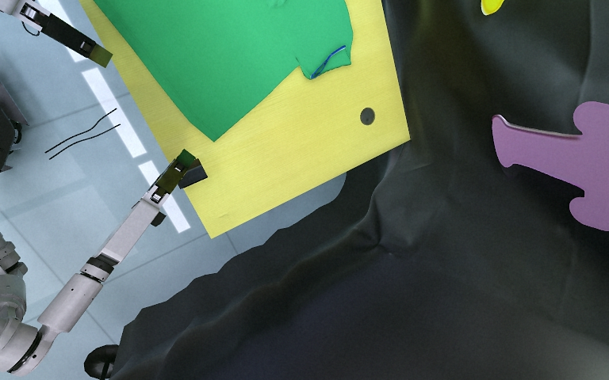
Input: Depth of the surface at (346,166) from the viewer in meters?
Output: 1.02
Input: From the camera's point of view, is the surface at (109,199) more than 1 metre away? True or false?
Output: True.
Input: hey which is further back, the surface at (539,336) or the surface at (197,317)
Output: surface at (197,317)
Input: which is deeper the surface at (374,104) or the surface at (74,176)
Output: surface at (74,176)
